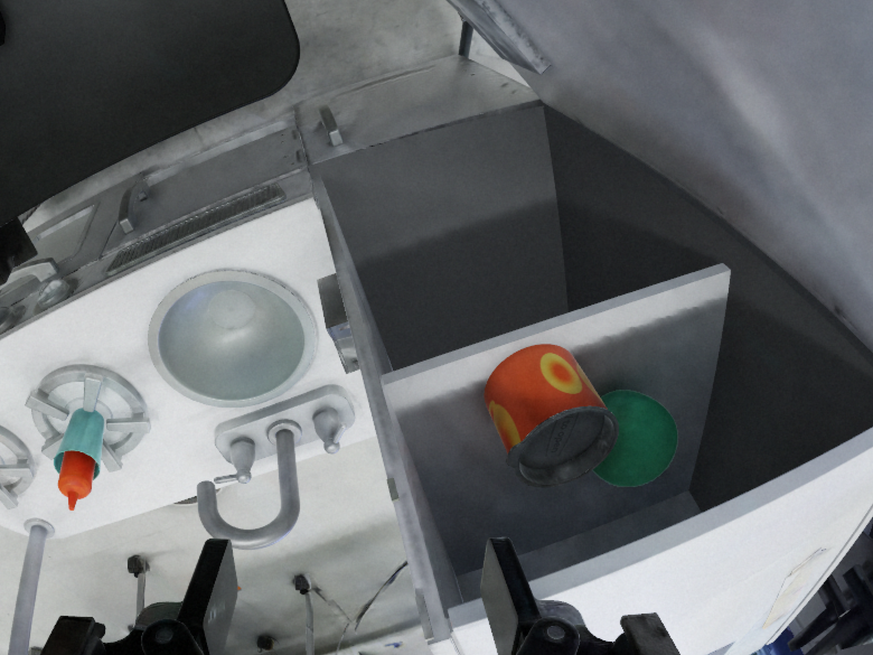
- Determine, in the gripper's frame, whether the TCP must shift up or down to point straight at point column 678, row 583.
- down
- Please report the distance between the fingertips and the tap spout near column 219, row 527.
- 36.3 cm
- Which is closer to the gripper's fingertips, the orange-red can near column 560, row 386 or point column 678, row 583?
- point column 678, row 583
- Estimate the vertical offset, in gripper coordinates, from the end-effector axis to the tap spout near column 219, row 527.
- 19.1 cm down
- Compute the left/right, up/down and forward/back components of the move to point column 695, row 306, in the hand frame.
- 22.0 cm right, 4.3 cm up, 18.0 cm forward
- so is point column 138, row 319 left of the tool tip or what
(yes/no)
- yes
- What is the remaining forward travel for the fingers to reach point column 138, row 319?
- 36.3 cm
